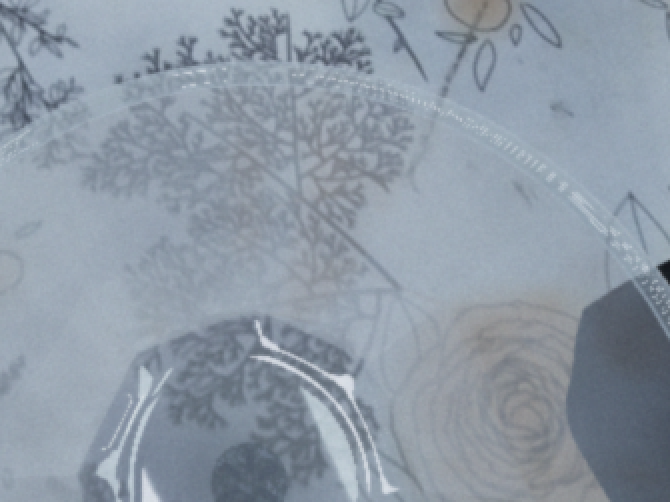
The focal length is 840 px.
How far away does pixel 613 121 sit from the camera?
162mm

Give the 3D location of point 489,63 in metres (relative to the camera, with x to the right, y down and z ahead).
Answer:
(0.029, -0.036, 0.162)

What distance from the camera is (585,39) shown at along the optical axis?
166 millimetres

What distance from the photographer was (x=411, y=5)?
16.4 centimetres

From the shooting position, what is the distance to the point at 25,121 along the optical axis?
0.148 m

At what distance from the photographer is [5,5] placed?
154mm

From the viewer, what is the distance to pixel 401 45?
0.530 feet

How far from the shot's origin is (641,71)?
0.543 ft

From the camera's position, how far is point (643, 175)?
159mm

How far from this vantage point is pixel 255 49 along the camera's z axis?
0.518ft
